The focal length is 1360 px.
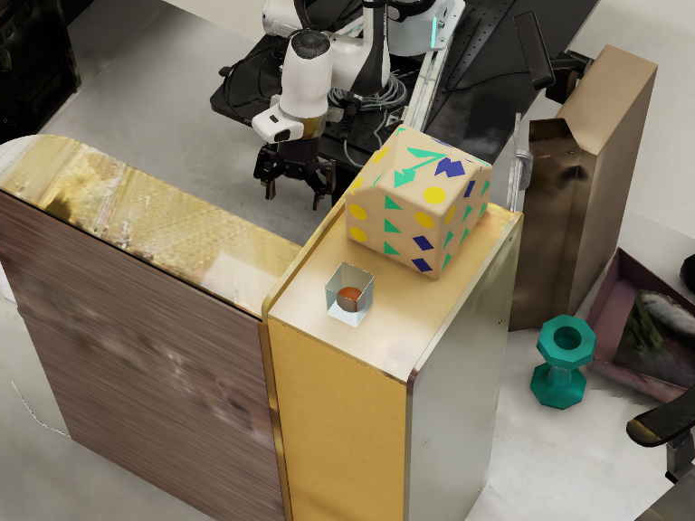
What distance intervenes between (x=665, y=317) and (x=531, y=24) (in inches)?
35.93

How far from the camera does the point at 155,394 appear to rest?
2.716 meters

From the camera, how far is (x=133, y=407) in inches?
111.63

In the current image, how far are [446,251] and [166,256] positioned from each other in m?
0.476

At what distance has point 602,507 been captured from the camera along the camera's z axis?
3.086 m

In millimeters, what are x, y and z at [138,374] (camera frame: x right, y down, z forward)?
(-412, 225, 2686)

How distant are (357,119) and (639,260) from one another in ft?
3.348

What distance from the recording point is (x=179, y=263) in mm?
2292

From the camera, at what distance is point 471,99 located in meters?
2.869

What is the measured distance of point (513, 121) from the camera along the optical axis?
2831mm

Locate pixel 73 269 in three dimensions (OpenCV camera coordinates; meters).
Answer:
(-0.495, 0.017, 2.473)

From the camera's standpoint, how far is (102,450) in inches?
124.29

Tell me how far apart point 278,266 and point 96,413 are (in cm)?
88.9

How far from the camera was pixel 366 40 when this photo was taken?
7.846 ft

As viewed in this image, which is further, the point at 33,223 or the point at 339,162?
the point at 339,162

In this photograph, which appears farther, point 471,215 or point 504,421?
point 504,421

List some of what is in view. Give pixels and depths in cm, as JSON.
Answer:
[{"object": "silver-grey door", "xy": [516, 181], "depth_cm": 241.2}, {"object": "patterned block", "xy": [415, 178], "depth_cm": 213.1}]

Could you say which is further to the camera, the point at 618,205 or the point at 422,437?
the point at 618,205
